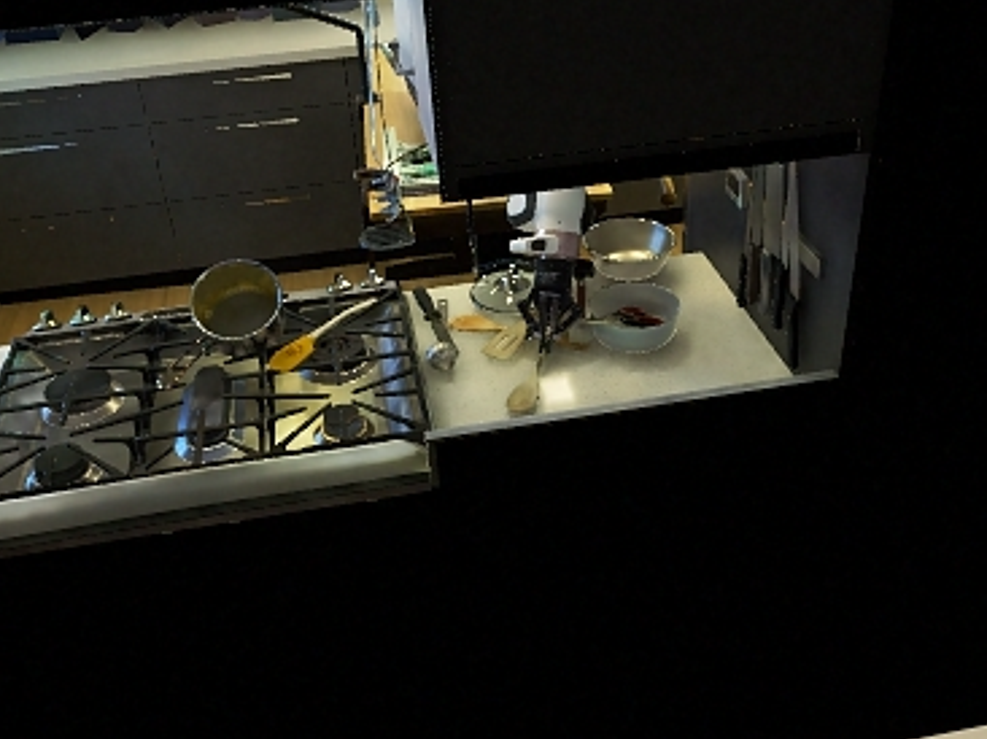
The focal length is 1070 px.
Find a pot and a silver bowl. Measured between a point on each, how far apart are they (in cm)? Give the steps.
Pot: at (230, 327), depth ≈ 206.6 cm
Silver bowl: at (610, 238), depth ≈ 235.3 cm
Difference across the image ≈ 78.4 cm
Depth difference = 235.3 - 206.6 = 28.7 cm
Total distance = √(difference across the image² + depth difference²) = √(78.4² + 28.7²) = 83.5 cm
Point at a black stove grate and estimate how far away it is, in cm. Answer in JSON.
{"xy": [17, 343], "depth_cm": 208.5}
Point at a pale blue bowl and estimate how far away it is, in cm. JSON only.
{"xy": [632, 298], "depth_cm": 214.1}
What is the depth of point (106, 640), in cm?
175.9
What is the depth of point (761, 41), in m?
1.425
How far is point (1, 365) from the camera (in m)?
2.099
